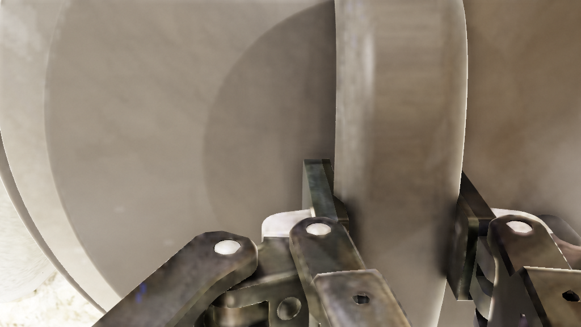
Q1. What's the camera's distance to the spot at (446, 326)?
A1. 8.6 inches

Q2. Find out if the spot at (212, 160) is farther than 20 inches from the camera
A2. no

Q3. In three-dimensional space, how far apart are the spot at (264, 29) and the spot at (276, 146)?
A3. 1.4 inches

